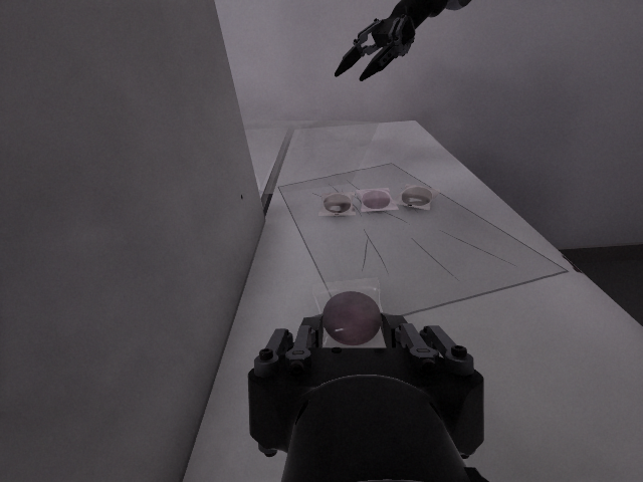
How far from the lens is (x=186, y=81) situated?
0.229 m

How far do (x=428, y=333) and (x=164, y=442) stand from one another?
0.571 ft

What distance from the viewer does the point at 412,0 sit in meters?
0.446

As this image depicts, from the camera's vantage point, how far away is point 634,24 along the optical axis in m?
0.794

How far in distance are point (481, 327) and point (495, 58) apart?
36.09 inches

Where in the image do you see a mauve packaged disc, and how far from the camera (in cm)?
(383, 195), 46.3 cm

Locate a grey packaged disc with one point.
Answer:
[415, 193]

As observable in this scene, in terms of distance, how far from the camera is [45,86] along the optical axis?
11.3 centimetres

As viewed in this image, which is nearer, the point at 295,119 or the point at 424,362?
the point at 424,362

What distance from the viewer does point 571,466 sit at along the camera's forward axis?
186 millimetres

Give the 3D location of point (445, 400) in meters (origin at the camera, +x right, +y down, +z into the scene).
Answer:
(0.042, 0.054, 0.096)

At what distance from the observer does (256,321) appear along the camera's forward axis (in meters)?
0.299

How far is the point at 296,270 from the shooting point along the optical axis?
1.186ft

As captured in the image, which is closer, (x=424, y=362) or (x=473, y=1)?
(x=424, y=362)

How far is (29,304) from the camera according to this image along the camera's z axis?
10.2cm

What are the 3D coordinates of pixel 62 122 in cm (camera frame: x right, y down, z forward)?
(-11.0, -5.0, 11.9)

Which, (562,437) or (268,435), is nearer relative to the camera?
(268,435)

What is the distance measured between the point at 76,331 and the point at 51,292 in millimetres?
21

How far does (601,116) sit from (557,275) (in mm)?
1009
